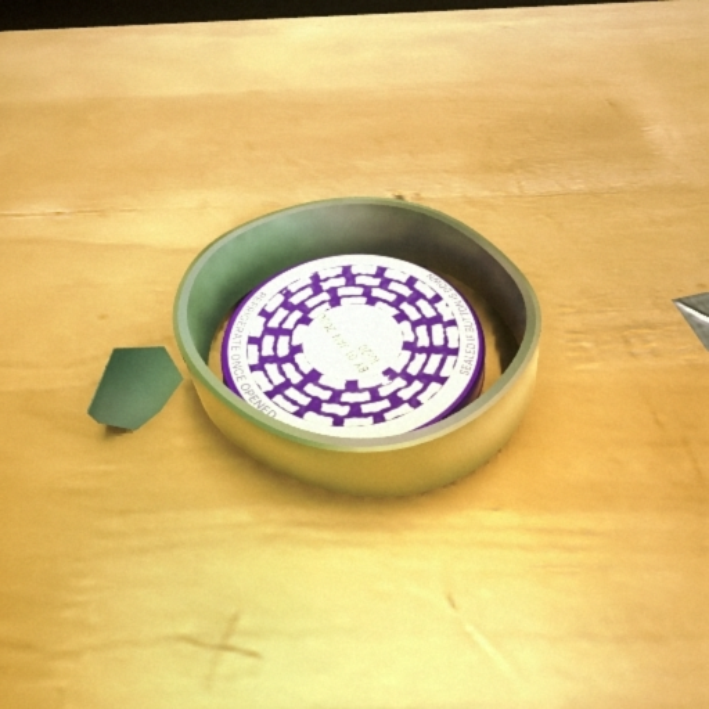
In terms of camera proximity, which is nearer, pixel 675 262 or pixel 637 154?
pixel 675 262

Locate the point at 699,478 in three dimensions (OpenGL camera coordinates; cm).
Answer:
(7.6, -2.7, -14.6)

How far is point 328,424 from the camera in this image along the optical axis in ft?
0.489

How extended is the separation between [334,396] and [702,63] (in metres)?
0.227

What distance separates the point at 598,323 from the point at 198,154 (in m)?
0.151

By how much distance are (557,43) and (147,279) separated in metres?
0.208

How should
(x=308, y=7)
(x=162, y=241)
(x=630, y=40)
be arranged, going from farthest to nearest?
(x=308, y=7) → (x=630, y=40) → (x=162, y=241)

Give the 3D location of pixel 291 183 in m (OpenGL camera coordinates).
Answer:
(-0.021, 0.058, -0.225)

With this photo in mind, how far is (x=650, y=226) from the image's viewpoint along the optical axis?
0.203 m

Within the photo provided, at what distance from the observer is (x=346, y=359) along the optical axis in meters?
0.163

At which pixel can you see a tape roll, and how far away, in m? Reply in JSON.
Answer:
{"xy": [373, 471], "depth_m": 0.132}

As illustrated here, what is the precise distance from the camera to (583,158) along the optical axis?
0.229 m

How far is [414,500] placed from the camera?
0.474 feet

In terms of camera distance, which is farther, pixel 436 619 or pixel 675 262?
pixel 675 262

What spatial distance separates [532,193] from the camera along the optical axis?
0.217 m

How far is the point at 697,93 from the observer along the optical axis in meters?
0.255

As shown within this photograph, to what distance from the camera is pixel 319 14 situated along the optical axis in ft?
1.834

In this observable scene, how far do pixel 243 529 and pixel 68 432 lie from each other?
0.171 feet
